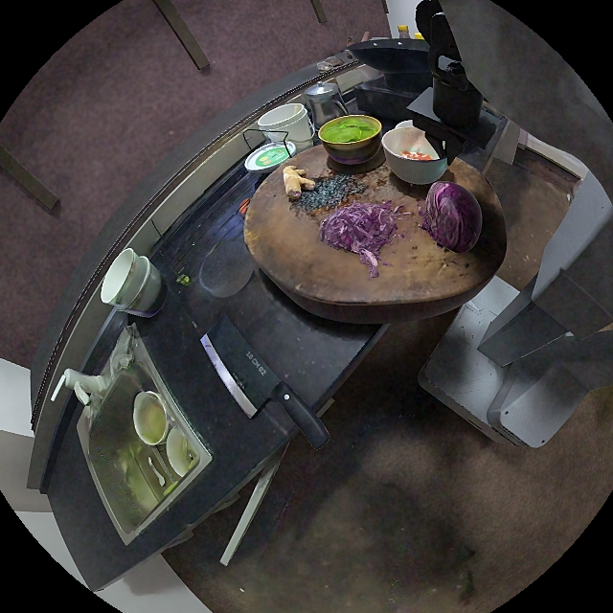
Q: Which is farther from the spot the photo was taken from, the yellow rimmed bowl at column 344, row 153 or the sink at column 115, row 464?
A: sink
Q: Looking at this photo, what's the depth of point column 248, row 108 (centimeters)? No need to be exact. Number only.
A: 65
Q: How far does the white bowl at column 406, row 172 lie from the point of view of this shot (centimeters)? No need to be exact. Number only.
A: 30
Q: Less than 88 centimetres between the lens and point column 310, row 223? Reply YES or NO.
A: YES
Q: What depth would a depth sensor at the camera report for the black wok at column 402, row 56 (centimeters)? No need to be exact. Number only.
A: 31
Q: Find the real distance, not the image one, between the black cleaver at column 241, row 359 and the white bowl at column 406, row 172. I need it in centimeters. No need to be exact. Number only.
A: 38
